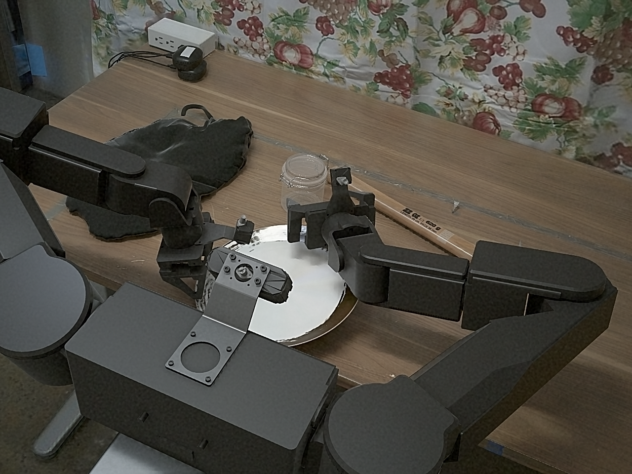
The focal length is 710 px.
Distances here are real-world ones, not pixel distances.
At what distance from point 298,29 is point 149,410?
1.074 meters

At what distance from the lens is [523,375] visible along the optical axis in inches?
30.86

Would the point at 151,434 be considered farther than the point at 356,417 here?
Yes

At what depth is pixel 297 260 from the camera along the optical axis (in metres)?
1.157

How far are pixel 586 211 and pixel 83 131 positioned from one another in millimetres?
989

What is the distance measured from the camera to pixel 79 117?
4.715 feet

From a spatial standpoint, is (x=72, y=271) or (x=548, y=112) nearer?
(x=72, y=271)

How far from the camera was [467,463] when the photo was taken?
1.917 meters

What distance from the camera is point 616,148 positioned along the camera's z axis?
4.791ft

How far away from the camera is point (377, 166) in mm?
1403

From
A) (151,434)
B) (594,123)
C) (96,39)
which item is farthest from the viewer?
(96,39)

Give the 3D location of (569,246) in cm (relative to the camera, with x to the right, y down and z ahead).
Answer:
(45.5, 1.6, 127.6)

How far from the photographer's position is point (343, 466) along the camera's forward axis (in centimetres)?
65.2

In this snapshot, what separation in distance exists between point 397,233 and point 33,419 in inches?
47.55

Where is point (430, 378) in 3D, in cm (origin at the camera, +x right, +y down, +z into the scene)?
(12.4, 15.3, 76.5)

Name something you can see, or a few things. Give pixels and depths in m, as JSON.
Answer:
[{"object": "black adapter", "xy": [183, 58], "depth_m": 1.540}, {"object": "clear container", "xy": [307, 181], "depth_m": 1.216}, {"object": "white power strip box", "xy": [171, 38], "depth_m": 1.631}]

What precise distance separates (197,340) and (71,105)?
0.903m

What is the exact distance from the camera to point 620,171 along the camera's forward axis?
148.3cm
